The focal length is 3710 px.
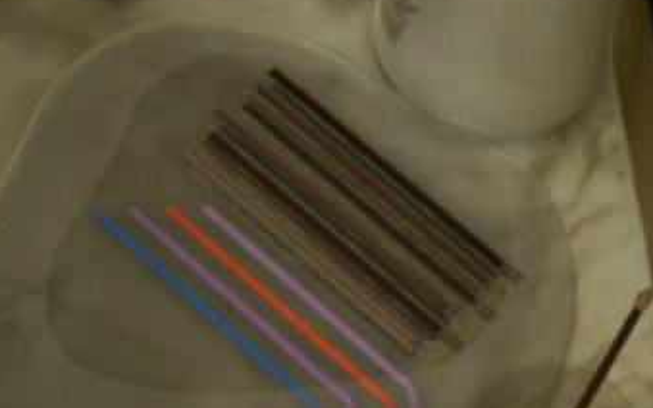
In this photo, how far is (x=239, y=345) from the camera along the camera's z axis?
2.112m

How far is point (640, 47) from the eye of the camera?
2.148 metres

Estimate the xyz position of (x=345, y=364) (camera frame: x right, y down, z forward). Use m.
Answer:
(0.011, 0.091, 2.107)

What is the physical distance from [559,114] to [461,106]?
0.063 meters

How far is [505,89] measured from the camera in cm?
216.2

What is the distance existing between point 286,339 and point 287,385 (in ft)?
0.098

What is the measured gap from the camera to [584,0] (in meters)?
2.119

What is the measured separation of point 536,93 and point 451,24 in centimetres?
7.7

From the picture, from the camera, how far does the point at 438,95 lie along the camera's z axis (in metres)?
2.180

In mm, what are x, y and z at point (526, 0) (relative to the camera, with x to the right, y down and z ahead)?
(113, -115, 2098)

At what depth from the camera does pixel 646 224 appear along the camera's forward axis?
2162 mm

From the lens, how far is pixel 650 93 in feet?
6.980

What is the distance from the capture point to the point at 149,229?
214.9 centimetres

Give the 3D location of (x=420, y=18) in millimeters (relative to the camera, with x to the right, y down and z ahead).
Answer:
(54, -107, 2144)

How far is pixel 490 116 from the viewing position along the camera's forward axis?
2182 millimetres

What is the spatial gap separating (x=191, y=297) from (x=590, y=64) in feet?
0.905

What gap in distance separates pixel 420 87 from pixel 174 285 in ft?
0.631

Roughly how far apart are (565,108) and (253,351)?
9.78 inches
